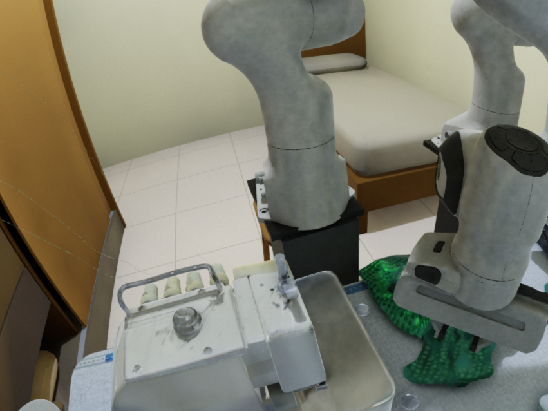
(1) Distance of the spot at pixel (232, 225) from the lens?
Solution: 2130 millimeters
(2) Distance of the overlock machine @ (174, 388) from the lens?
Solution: 301 millimeters
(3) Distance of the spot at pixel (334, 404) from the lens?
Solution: 328 millimeters
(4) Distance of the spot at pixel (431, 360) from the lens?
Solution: 443 millimeters
